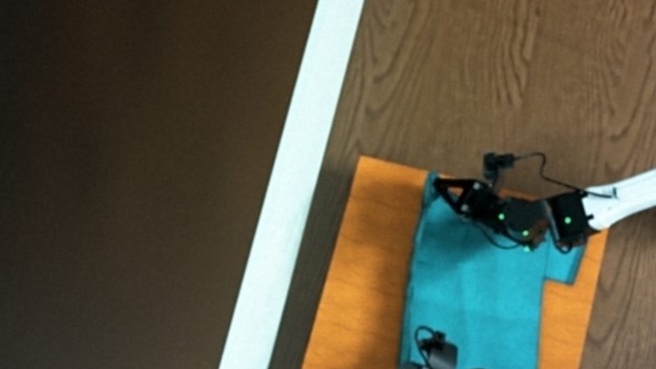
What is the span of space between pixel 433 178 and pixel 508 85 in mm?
445

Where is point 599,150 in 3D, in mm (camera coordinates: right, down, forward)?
(516, -64, 2908)

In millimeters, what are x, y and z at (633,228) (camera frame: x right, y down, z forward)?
(569, 83, 2854)

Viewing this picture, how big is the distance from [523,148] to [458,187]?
38.3cm

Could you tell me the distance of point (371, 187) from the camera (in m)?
2.799

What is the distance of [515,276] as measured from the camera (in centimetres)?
272.9

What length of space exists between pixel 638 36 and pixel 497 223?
66.6 cm

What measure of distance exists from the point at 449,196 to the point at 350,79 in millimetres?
494

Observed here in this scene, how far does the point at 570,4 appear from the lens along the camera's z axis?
301.3cm

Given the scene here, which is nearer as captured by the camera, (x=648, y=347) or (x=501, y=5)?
(x=648, y=347)

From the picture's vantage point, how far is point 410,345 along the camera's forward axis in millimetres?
2613

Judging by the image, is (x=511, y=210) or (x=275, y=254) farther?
(x=275, y=254)

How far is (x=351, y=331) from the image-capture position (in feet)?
8.893

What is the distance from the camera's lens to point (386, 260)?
2752mm

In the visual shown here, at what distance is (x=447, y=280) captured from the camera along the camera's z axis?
272.7 centimetres

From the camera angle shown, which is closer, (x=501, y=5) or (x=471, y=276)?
(x=471, y=276)

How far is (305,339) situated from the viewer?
2.805 m

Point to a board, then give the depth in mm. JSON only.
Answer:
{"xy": [348, 319], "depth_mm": 2718}
